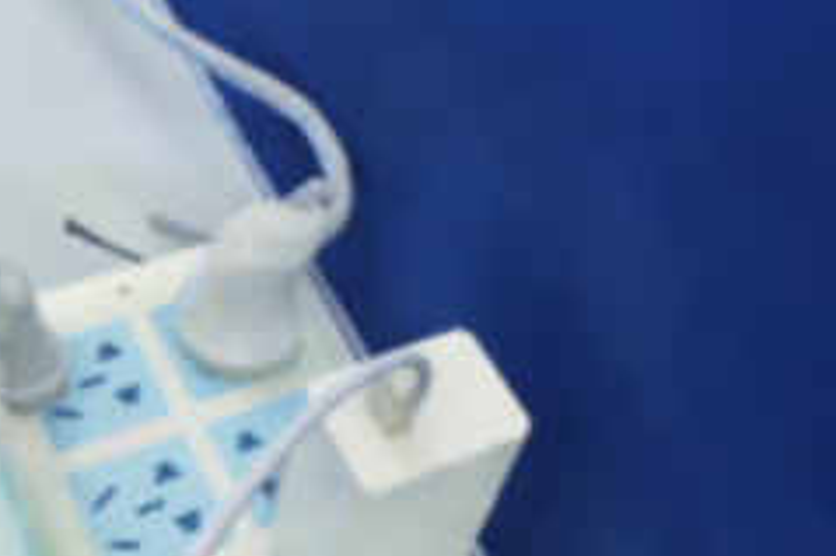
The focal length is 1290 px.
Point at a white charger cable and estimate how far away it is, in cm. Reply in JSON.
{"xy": [421, 361], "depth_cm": 24.1}
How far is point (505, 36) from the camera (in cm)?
29.1
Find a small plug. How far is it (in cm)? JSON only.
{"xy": [15, 316], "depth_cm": 31.3}
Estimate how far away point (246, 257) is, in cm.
34.5
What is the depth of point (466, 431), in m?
0.275
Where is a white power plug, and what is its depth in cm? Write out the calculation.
Location: (232, 288)
Endpoints: (227, 380), (264, 203)
Size in pixels = √((264 - 227)² + (380 - 203)²) = 181 px
True size ≈ 5.0 cm
Depth = focal length × true size / size in pixels = 1290 × 5.0 / 181 = 35.6 cm
